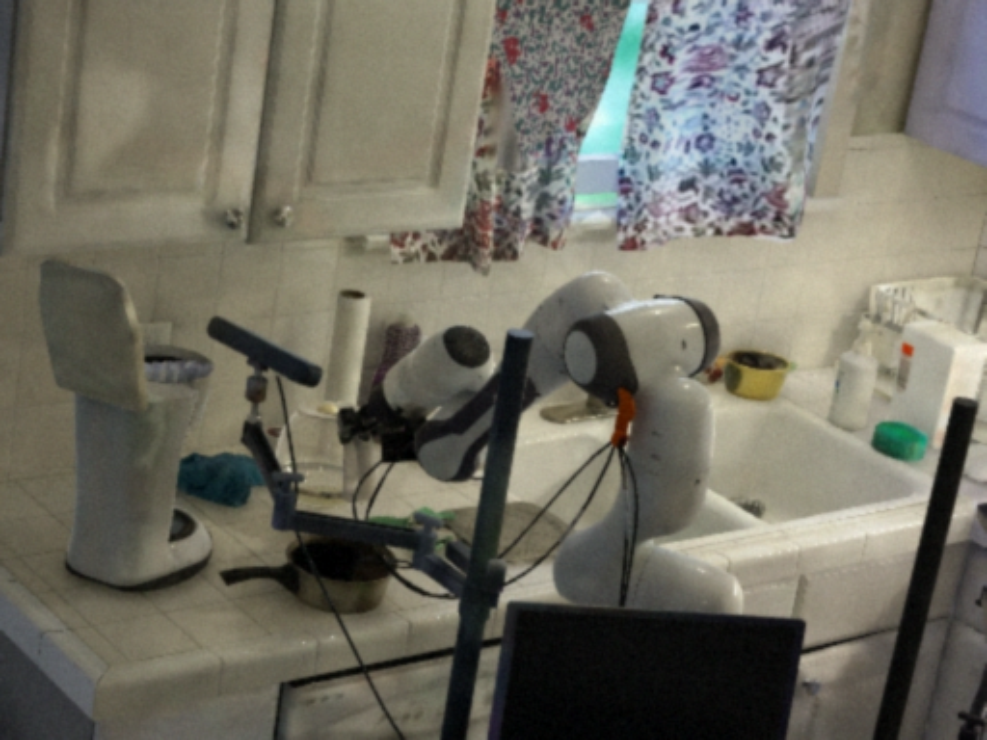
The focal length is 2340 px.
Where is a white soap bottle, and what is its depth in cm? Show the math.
Pixel: (851, 374)
Edge pixels: (844, 429), (867, 322)
Size in the image = sqrt((867 - 844)**2 + (429 - 322)**2) = 109 px
Actual size ~ 20.8 cm
Distance = focal length * actual size / size in the image = 2340 * 20.8 / 109 = 446.5 cm
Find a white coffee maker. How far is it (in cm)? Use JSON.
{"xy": [120, 413], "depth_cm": 320.4}
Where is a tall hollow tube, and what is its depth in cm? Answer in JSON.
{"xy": [344, 324], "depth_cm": 379.0}
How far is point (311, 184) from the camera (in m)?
3.355
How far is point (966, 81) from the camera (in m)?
4.427
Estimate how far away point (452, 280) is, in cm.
400.4
